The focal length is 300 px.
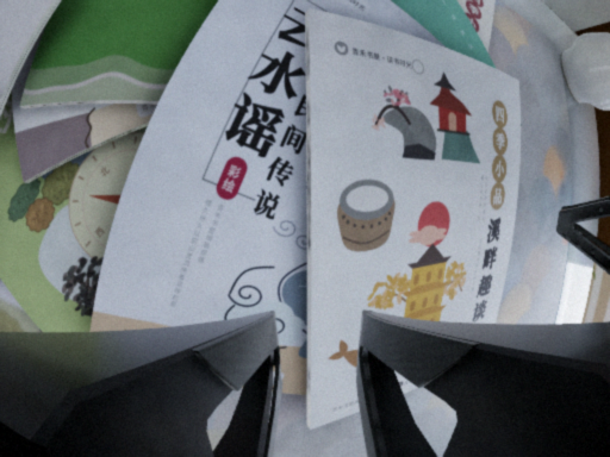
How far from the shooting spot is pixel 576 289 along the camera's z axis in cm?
28.2

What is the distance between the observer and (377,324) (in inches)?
2.42

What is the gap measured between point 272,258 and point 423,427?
0.725 feet

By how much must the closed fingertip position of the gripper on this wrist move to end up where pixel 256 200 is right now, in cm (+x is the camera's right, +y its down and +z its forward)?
(-2.4, -4.3, 4.0)

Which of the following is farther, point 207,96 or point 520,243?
point 520,243

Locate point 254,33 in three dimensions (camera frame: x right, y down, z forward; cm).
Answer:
(-2.2, -8.5, 10.8)

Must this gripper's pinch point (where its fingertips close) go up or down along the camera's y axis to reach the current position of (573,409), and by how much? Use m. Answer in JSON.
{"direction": "up", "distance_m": 0.018}

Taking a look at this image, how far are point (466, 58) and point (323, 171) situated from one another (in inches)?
4.93

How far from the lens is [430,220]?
155mm

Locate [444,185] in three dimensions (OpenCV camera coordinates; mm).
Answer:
(80, -25, 154)

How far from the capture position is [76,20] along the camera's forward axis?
3.63 inches

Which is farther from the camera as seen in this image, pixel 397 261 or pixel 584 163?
pixel 584 163

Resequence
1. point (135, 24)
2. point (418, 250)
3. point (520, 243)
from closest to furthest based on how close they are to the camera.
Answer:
1. point (135, 24)
2. point (418, 250)
3. point (520, 243)

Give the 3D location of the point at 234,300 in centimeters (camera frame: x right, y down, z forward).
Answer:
(-3.2, 3.3, 13.0)

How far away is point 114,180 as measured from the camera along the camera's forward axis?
0.386 ft

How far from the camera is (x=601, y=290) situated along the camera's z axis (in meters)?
1.020

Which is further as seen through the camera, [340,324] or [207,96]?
[340,324]

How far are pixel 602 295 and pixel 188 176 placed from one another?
76.71 inches

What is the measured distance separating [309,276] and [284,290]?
1.4 cm

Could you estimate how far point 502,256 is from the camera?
19.0cm

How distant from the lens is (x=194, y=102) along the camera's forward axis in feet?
0.349

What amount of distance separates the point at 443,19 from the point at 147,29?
0.605ft

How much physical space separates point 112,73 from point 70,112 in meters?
0.028

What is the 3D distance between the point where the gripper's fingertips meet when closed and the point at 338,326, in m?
0.066

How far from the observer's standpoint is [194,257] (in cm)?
11.9

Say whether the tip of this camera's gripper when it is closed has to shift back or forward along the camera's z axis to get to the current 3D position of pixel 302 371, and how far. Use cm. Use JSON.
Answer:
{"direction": "forward", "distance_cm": 6.8}

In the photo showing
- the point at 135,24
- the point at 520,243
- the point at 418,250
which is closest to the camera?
the point at 135,24
